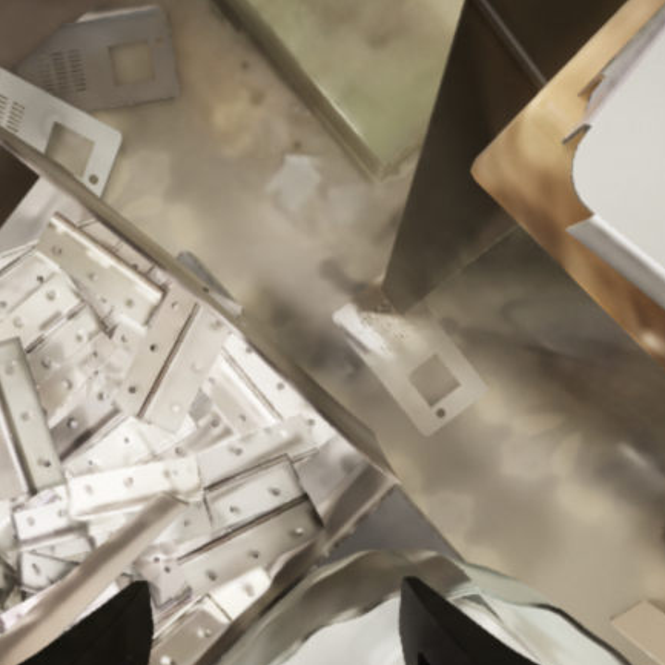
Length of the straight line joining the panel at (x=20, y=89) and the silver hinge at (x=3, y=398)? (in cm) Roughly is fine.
86
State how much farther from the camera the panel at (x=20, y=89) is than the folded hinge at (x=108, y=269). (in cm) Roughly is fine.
61
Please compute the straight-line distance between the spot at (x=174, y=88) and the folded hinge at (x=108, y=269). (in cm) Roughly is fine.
79
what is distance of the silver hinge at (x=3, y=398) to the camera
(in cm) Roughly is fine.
22
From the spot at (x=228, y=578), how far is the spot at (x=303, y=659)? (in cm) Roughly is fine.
6
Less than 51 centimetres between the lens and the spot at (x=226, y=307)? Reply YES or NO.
YES
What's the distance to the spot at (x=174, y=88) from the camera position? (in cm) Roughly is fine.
92
